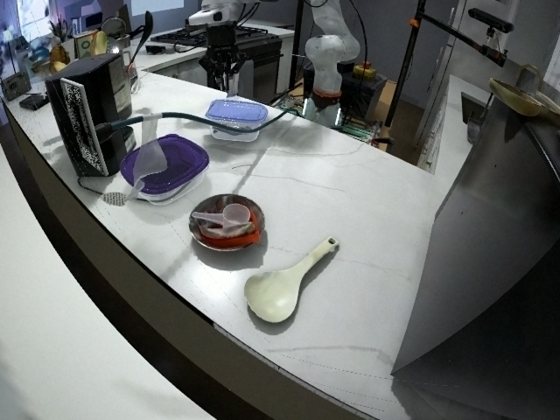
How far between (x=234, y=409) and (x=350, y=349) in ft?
3.076

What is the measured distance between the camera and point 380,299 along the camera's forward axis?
421mm

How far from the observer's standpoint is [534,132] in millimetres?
189

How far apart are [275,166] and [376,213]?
0.832 feet

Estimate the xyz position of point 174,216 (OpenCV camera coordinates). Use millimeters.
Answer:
(-200, 12, 506)

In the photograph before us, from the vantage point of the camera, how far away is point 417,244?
1.684 ft

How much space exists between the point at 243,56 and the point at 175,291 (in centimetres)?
56.7

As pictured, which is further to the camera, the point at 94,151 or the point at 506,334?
the point at 94,151

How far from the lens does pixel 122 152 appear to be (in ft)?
1.943

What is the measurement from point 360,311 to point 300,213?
0.729 ft

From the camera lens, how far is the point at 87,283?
4.197ft

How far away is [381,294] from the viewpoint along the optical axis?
42.8cm

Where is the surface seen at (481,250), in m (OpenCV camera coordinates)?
(0.207, 0.042, 0.233)

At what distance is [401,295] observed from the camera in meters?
0.429

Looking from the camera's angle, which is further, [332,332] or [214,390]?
[214,390]

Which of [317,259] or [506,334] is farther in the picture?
[317,259]

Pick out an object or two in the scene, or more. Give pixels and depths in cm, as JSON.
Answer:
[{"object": "blue plastic lid", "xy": [220, 106], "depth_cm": 69.9}, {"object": "black spoon", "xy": [148, 14], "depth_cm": 62.6}, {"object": "clear plastic container", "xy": [166, 198], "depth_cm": 50.5}, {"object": "pale spoon", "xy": [276, 309], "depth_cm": 39.1}]

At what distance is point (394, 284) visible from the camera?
0.443 m
